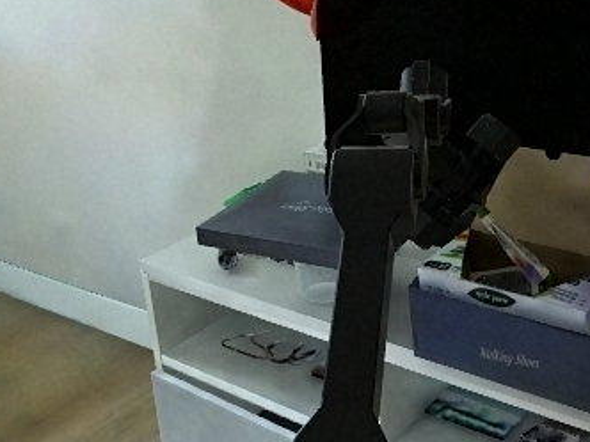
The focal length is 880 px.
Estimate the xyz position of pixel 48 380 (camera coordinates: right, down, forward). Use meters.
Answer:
(-0.680, 0.440, 2.467)

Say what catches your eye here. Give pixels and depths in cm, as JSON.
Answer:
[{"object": "food pouch", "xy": [516, 249], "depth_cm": 117.6}]

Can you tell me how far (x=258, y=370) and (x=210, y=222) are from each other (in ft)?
1.220

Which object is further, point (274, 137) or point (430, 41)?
point (274, 137)

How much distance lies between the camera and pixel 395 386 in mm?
1428

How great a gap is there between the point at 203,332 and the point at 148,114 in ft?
2.192

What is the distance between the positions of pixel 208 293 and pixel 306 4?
538mm

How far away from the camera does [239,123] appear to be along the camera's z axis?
6.711 feet

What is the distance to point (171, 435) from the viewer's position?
5.858 ft

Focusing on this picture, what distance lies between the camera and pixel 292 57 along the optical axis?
1.877m

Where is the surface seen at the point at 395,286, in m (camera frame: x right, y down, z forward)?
(0.169, 0.110, 1.506)

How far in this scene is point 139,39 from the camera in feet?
7.085

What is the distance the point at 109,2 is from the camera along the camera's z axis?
2.181m

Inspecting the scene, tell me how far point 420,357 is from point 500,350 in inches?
5.57

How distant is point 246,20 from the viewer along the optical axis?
1921 mm

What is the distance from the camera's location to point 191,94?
2.113 meters

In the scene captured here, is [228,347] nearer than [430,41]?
No
